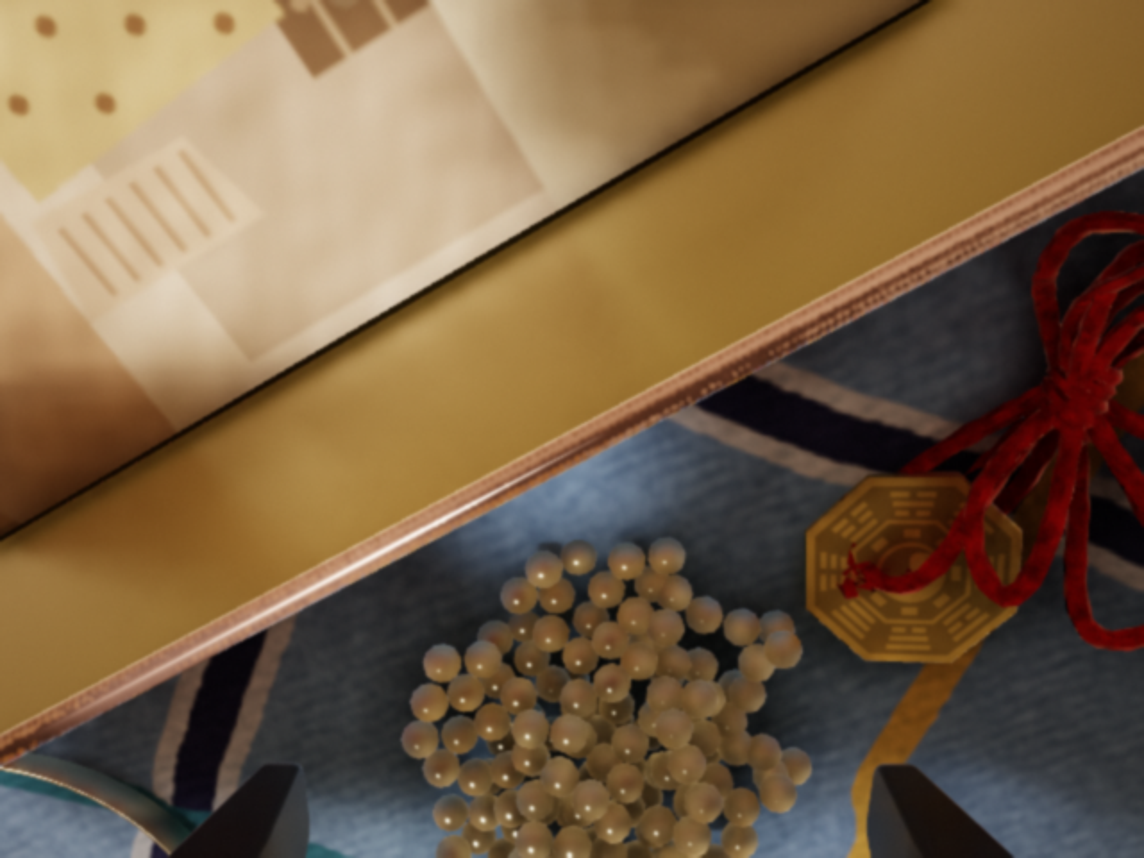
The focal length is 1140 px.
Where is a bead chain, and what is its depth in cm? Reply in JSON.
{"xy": [708, 785], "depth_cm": 12.7}
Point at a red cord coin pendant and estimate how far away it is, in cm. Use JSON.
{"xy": [892, 549], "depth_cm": 13.0}
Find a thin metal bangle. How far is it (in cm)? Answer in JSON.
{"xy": [93, 785], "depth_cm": 14.4}
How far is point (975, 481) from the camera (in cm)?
12.3
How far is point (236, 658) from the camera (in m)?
0.139
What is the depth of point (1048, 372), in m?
0.121
